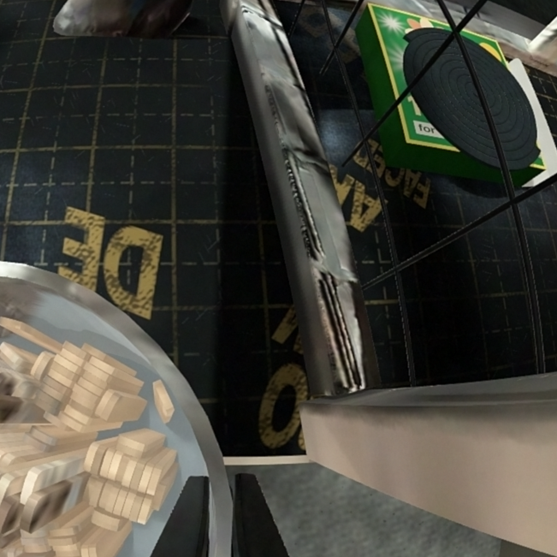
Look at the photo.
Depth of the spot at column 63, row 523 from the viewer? Approximately 12.4 cm.
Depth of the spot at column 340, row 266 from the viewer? Approximately 21.1 cm.
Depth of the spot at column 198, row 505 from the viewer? Approximately 7.8 cm.
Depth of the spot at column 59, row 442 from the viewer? Approximately 13.5 cm.
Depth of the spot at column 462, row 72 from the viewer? Approximately 28.4 cm.
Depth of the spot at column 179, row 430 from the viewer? Approximately 19.8 cm.
